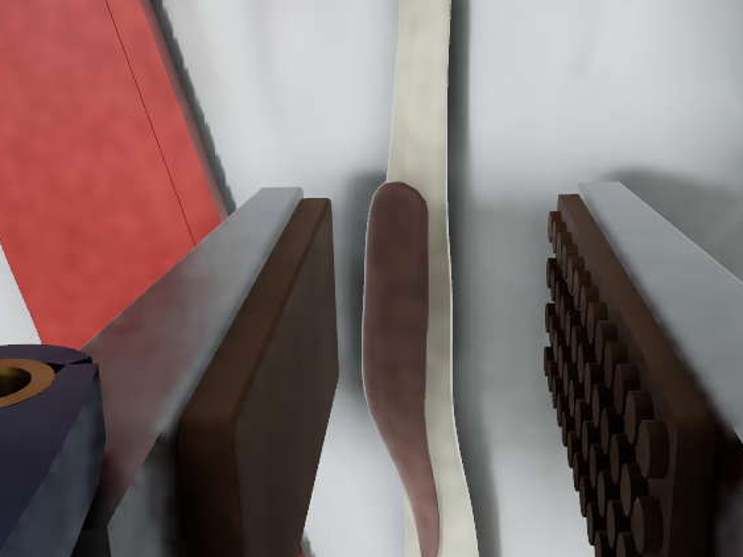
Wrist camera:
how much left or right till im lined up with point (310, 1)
left 1.5 centimetres
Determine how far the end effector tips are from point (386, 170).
2.5 centimetres
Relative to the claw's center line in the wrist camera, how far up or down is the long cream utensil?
down 1.8 centimetres
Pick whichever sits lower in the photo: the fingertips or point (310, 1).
the fingertips
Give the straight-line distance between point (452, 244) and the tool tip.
2.3 centimetres
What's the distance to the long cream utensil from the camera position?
11.9 centimetres
